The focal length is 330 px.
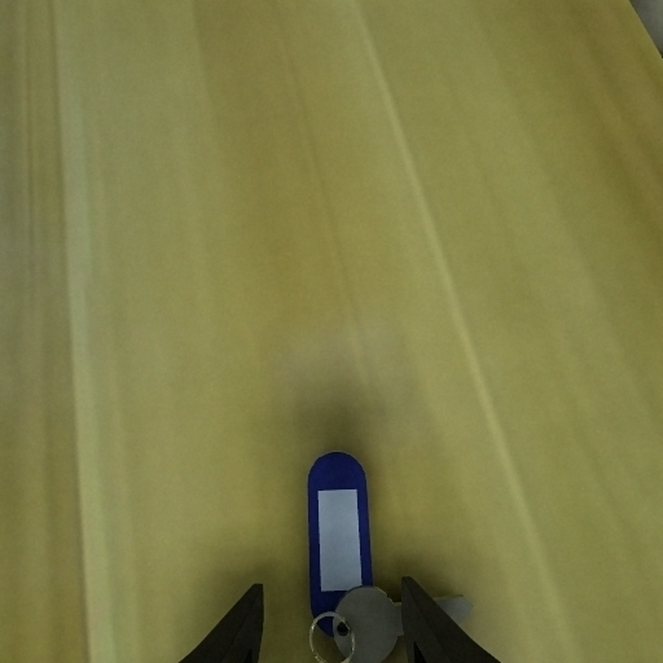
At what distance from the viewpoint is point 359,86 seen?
0.169 meters

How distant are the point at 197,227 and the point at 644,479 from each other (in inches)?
8.42

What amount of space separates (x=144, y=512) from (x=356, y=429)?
89 millimetres

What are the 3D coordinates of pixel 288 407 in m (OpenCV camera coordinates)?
(-0.018, 0.031, 0.134)

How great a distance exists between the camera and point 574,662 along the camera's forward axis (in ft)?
0.370

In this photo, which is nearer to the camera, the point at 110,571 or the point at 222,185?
the point at 110,571

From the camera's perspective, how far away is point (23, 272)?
0.151 meters

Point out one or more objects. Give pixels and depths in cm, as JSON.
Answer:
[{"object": "key", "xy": [356, 635], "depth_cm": 11.1}]

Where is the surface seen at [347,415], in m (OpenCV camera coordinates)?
(0.007, 0.034, 0.133)

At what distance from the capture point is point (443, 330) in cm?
13.9

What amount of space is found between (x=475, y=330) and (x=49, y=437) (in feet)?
0.603

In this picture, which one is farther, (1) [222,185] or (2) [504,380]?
(1) [222,185]

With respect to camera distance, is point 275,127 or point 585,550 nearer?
point 585,550

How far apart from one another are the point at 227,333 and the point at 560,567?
0.157m

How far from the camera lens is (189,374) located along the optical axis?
139mm

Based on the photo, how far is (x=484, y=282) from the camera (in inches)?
5.65

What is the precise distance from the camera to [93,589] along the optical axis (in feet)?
0.400

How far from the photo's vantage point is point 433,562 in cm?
12.1
